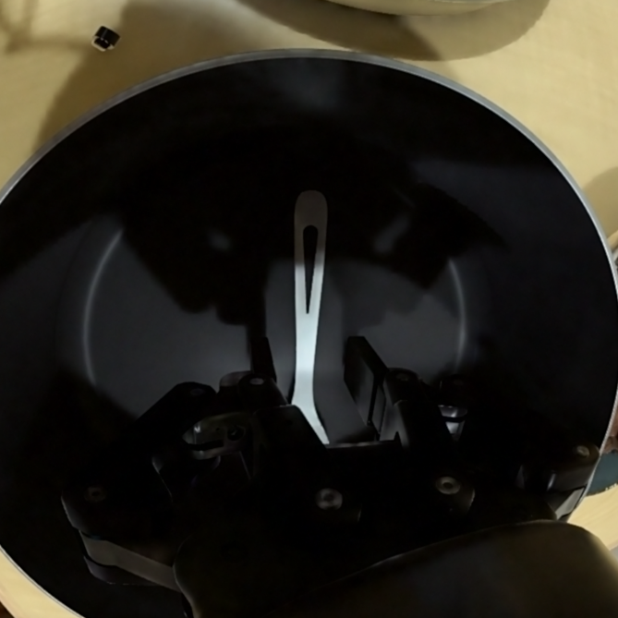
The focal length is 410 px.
Ignoring sideways offset, pixel (393, 222) is ahead of the fingertips along the gripper's axis by 6 millimeters.
For the tool tip to get to pixel (116, 295), move it 80 millimeters left, 27 millimeters up and 7 millimeters forward.
In the plane normal to the approach direction, the tool must move to align with pixel (393, 222) by 36 millimeters right and 57 millimeters up.
